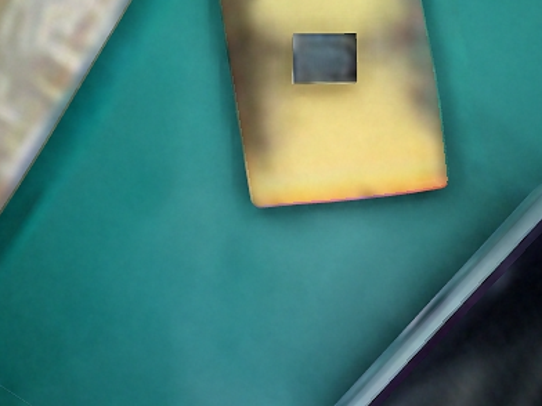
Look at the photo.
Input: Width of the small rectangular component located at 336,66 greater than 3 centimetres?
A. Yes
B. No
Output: B.
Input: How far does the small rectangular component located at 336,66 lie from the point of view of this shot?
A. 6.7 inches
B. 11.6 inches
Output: A.
